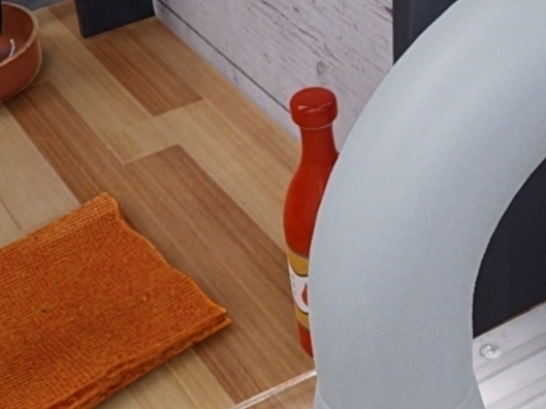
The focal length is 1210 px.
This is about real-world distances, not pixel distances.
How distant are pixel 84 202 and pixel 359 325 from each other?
40.7 cm

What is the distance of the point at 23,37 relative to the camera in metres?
0.699

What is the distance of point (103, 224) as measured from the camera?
53.6 cm

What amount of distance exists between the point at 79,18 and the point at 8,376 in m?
0.293

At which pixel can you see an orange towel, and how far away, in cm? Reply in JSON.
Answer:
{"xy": [11, 368], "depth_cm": 46.6}

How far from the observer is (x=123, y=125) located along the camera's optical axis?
62.3 centimetres

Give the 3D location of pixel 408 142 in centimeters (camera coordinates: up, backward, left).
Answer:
(0.9, -16.7, -1.9)

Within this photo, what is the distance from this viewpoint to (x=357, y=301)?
17.5cm

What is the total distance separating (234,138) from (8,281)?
14.3 centimetres

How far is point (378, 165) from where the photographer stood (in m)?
0.170

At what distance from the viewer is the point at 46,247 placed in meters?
0.527

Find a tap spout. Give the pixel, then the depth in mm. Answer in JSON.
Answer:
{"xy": [476, 75], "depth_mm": 165}

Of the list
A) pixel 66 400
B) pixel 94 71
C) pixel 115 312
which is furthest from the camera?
pixel 94 71

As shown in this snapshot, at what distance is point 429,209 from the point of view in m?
0.168

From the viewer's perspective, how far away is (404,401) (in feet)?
0.604

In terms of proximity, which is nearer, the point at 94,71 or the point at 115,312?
the point at 115,312

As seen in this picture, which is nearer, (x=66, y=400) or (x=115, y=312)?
(x=66, y=400)

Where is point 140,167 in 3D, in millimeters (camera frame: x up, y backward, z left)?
(18, -589, 64)

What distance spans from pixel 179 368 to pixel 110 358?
28 millimetres
